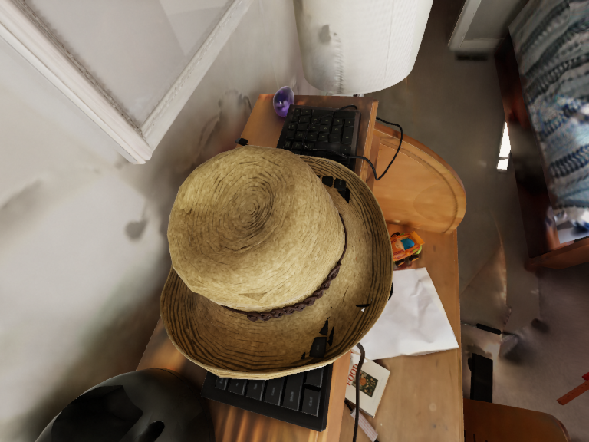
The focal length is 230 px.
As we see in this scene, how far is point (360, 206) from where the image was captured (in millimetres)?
324

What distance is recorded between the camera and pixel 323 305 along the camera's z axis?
0.255 metres

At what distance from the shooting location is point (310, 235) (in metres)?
0.188

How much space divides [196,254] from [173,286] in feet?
0.490

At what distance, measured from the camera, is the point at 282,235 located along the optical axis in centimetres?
17.7

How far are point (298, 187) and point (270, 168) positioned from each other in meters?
0.040

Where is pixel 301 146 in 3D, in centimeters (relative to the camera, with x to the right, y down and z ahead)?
(1.2, -12.0, 36.8)

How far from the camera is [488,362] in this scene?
103.9 cm

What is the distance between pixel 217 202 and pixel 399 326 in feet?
2.007

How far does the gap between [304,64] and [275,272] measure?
0.638 m

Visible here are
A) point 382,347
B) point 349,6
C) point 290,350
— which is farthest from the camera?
point 382,347

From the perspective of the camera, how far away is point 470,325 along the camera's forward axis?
120.4cm

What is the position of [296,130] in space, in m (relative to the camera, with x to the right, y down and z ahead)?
(0.003, -0.154, 0.389)

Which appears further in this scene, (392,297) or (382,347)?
(392,297)

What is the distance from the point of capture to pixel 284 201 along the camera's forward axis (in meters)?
0.187

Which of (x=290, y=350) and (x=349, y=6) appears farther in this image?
(x=349, y=6)

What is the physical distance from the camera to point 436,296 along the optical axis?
25.04 inches
